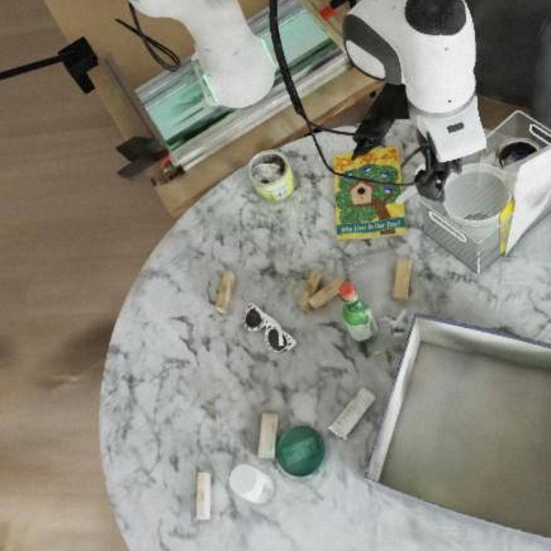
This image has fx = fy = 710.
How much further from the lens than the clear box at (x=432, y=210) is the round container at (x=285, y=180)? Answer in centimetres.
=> Around 20 centimetres, I think.
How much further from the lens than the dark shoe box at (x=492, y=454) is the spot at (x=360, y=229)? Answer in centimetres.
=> Around 23 centimetres, I think.
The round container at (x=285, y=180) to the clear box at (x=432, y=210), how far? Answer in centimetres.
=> 33 centimetres
